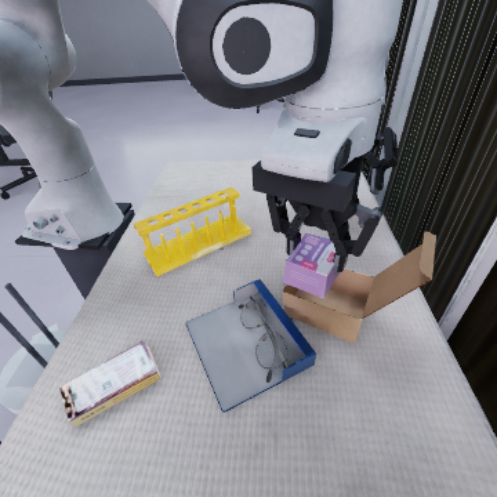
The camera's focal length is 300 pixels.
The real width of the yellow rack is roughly one hundred seven millimetres.
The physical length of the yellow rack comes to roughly two hundred five millimetres.
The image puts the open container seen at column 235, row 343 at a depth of four hundred fifty-five millimetres.
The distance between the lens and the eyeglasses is four hundred thirty-three millimetres.
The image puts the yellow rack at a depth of five hundred ninety-eight millimetres.
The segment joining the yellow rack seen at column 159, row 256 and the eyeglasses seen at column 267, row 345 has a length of two hundred eighty-six millimetres.
